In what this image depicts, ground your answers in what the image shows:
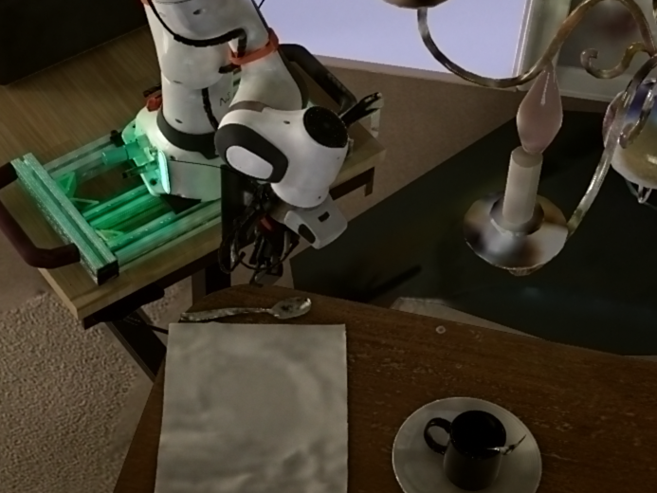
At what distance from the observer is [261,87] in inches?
81.27

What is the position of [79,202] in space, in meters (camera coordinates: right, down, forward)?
(-0.406, -0.072, 2.391)

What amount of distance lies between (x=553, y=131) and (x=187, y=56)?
3.537 ft

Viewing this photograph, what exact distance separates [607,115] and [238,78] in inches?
50.41

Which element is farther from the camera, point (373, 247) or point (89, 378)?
point (373, 247)

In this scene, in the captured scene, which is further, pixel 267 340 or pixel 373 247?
pixel 373 247

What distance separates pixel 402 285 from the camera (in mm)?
3413

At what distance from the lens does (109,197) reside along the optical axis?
94.28 inches

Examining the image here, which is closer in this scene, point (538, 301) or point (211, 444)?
point (211, 444)

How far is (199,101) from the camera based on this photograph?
2245 mm

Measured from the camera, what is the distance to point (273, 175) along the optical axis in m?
2.037

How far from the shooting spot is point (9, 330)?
3286mm

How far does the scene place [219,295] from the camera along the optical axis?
2.376m

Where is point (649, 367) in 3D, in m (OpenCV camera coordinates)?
(0.509, 0.191, 2.314)

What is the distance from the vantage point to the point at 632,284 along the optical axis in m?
3.446

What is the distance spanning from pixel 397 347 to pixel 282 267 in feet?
0.867

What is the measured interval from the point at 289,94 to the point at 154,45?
0.684 m
